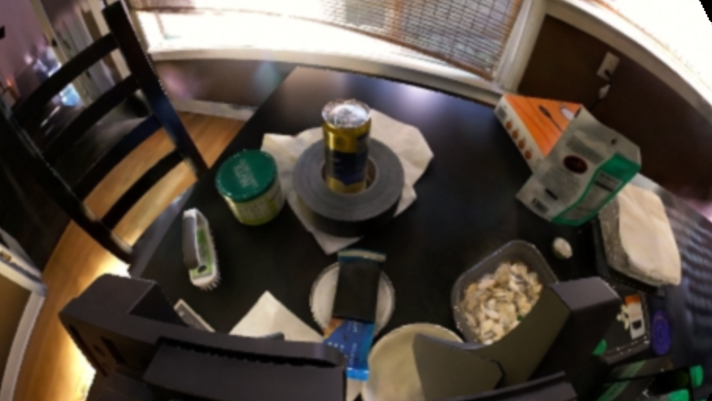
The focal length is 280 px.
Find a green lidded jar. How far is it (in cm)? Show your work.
Pixel: (275, 202)
Edges: (234, 216), (284, 194)
Span in pixels = √((284 - 234)² + (216 - 194)²) = 55 px
Physical span ≈ 7.9 cm
Depth = focal length × physical span / span in pixels = 280 × 7.9 / 55 = 40.2 cm
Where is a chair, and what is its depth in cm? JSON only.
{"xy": [76, 206], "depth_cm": 48.9}
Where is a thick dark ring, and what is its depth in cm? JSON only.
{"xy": [384, 181], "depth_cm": 37.6}
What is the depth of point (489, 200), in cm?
41.6
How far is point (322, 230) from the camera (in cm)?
38.1
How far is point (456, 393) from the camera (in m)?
0.083
